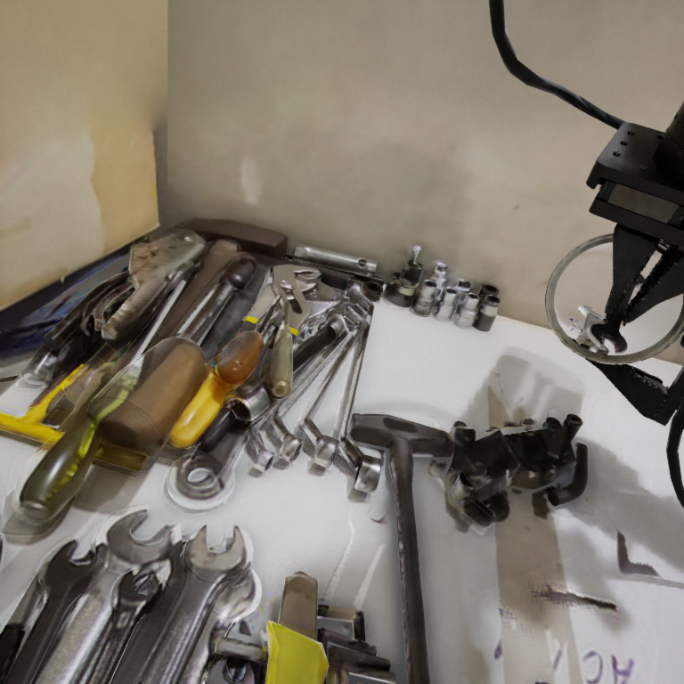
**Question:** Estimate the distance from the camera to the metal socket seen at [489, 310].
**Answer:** roughly 55.5 centimetres

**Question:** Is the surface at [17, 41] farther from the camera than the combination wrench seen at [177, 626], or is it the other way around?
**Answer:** the surface at [17, 41]

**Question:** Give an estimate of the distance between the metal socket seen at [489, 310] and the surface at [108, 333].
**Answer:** roughly 39.0 centimetres

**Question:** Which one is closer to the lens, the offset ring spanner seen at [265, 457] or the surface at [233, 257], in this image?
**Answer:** the offset ring spanner seen at [265, 457]

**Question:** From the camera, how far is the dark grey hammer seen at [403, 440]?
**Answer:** roughly 38.0 centimetres

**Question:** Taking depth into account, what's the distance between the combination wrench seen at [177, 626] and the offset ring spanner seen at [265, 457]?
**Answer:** roughly 11.7 centimetres

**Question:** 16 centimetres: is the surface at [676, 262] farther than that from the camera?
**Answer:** yes

